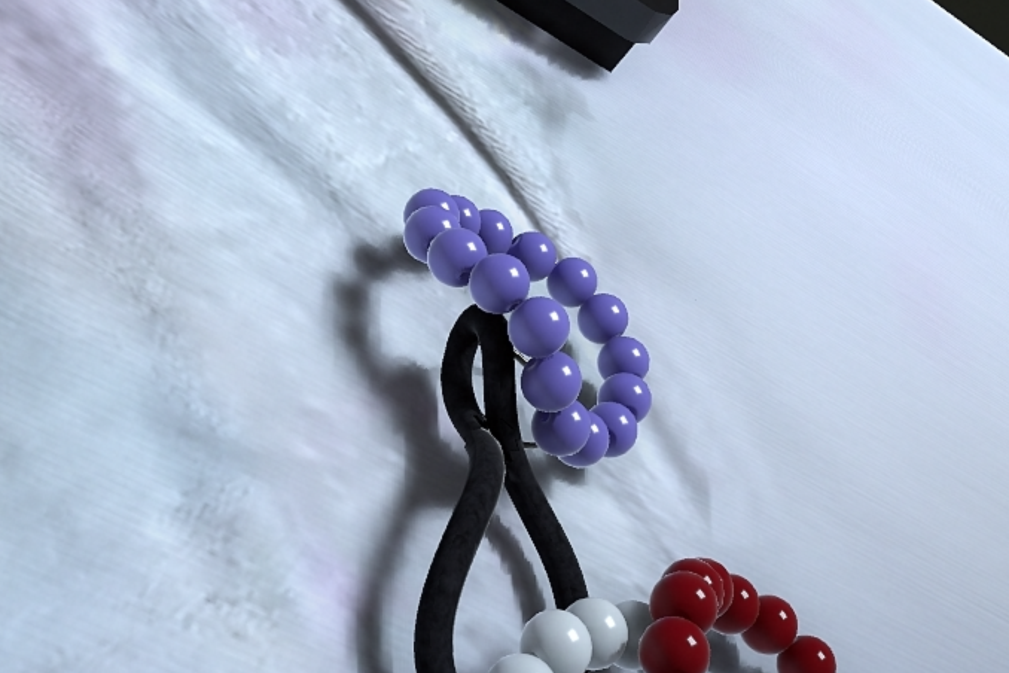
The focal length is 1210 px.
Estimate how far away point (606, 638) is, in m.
0.172
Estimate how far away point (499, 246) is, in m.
0.227
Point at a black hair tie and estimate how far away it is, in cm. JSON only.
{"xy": [441, 587], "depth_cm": 16.5}
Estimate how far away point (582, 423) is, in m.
0.197
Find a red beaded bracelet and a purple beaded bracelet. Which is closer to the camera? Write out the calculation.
Red beaded bracelet: pixel (689, 593), depth: about 17.6 cm
Purple beaded bracelet: pixel (448, 241), depth: about 19.7 cm
Depths: 17.6 < 19.7
Answer: red beaded bracelet
